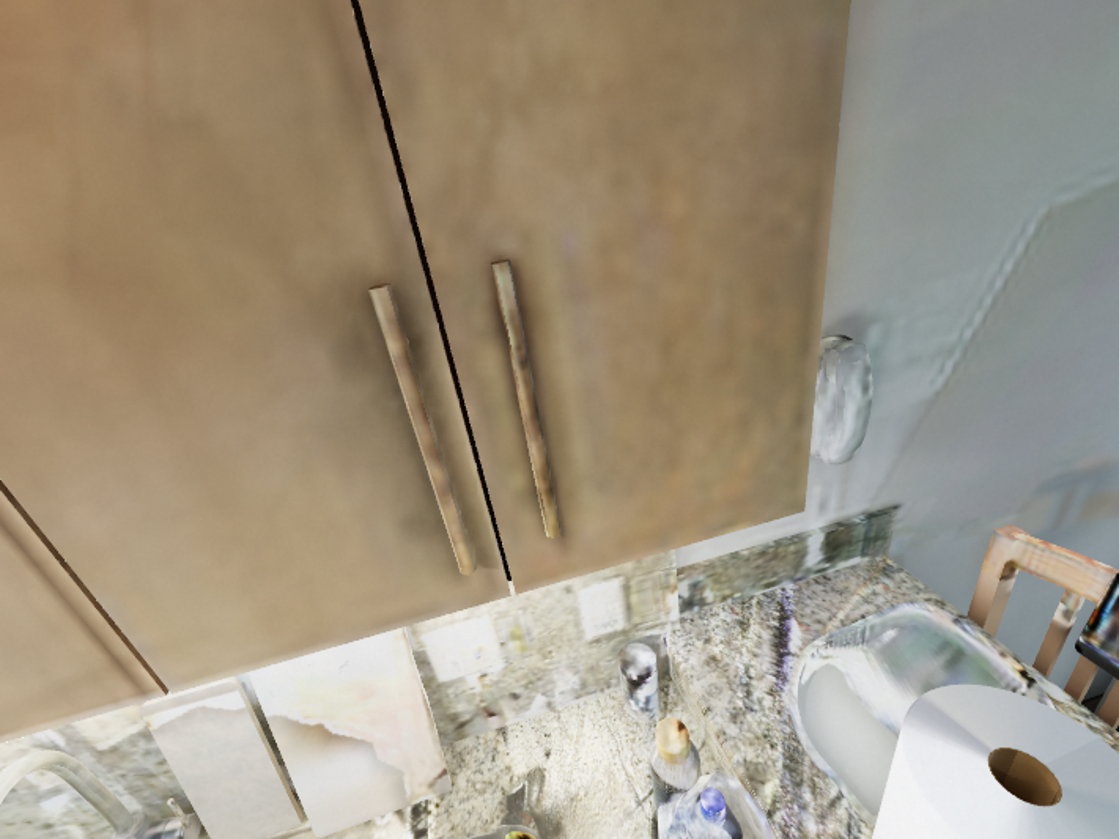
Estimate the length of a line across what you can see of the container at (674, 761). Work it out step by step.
True size ≈ 9.8 cm
Edges: (668, 718), (679, 797)
Size in pixels = √((679 - 668)² + (797 - 718)²) = 80 px
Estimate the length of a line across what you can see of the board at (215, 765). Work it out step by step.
True size ≈ 14.2 cm
Edges: (179, 783), (267, 742)
Size in pixels = √((267 - 179)² + (783 - 742)²) = 97 px
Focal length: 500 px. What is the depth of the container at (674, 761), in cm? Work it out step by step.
Distance = focal length · true size / size in pixels = 500 · 9.8 / 80 = 61.2 cm
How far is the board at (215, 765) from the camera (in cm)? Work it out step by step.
Distance = focal length · true size / size in pixels = 500 · 14.2 / 97 = 73.2 cm
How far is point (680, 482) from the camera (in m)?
0.397
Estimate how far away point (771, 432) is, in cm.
39.4
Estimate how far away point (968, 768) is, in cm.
40.4
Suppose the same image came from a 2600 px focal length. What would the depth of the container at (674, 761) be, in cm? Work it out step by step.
Distance = focal length · true size / size in pixels = 2600 · 9.8 / 80 = 318.5 cm
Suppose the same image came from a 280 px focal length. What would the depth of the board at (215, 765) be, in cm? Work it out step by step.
Distance = focal length · true size / size in pixels = 280 · 14.2 / 97 = 41.0 cm
